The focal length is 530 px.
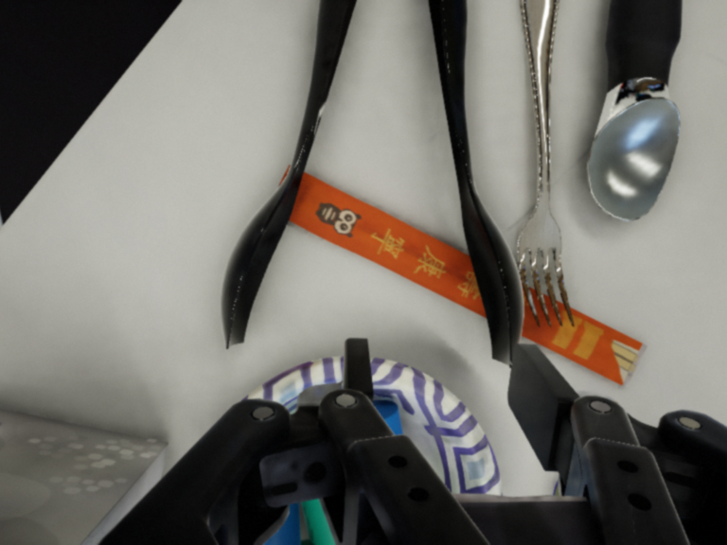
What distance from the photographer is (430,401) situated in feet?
0.834

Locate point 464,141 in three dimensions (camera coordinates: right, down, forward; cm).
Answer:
(5.0, -6.4, 25.8)

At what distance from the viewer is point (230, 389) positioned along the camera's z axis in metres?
0.287

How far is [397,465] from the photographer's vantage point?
9.1 centimetres

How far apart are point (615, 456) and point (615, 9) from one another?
261 mm

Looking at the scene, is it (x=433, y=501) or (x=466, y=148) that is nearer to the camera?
(x=433, y=501)

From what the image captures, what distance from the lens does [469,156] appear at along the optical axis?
0.847 feet

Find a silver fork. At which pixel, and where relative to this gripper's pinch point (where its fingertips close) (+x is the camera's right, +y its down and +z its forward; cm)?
(530,238), offset (6.9, -4.8, 12.0)

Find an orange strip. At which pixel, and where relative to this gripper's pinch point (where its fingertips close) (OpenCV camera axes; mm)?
[361,234], offset (-25, -50, 113)

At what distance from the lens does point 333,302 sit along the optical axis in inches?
11.37

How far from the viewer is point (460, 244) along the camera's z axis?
29.2 centimetres

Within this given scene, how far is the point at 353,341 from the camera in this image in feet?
0.520

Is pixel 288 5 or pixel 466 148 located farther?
pixel 288 5

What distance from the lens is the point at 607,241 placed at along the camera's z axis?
0.296 m

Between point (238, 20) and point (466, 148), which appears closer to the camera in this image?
point (466, 148)

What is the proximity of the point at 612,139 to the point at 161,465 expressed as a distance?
0.970 feet

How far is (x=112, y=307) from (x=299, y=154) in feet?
0.429

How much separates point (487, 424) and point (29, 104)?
1.064 meters

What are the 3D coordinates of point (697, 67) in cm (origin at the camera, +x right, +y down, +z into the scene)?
(18.9, -11.6, 29.6)
